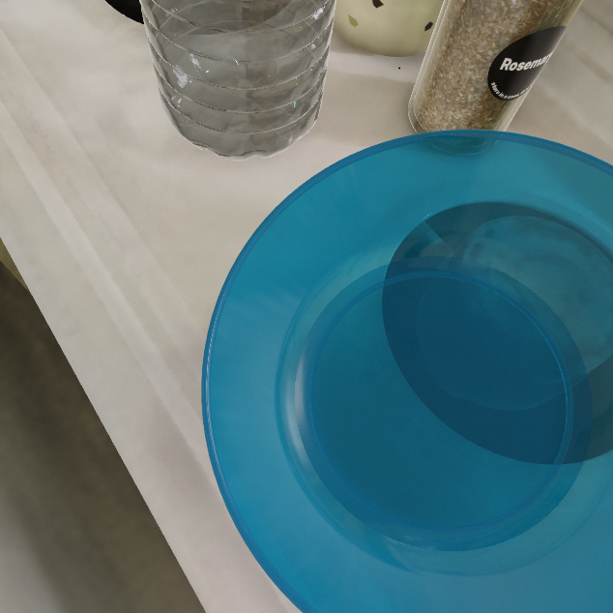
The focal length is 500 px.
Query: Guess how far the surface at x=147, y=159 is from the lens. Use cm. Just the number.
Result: 19.8
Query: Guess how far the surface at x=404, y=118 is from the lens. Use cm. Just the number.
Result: 22.0
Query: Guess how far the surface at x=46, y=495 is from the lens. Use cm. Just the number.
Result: 20.8
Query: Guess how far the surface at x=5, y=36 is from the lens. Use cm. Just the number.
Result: 21.6
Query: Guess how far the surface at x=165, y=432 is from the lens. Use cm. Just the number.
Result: 13.0
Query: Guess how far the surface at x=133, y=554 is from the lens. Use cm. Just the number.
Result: 28.5
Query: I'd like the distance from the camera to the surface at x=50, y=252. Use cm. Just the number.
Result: 15.0
